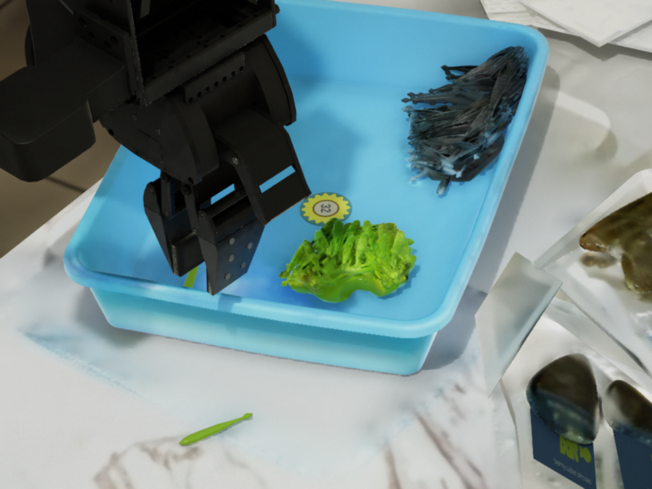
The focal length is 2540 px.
Operator: How much extra distance from the camera does the surface at (x=408, y=156) have compared with the surface at (x=51, y=68)?
Robot: 1.1 feet
Operator: How far away from the viewer does the surface at (x=253, y=325) sit?
Robot: 4.7 feet
Operator: Which of the two, the green soft lure at (x=198, y=434) or the surface at (x=414, y=42), is further from the camera?
Robot: The surface at (x=414, y=42)
Operator: How much distance separates the camera from the surface at (x=71, y=53)?
Robot: 4.2 feet
Operator: Report the depth value at the surface at (x=390, y=244).
Robot: 5.0 feet
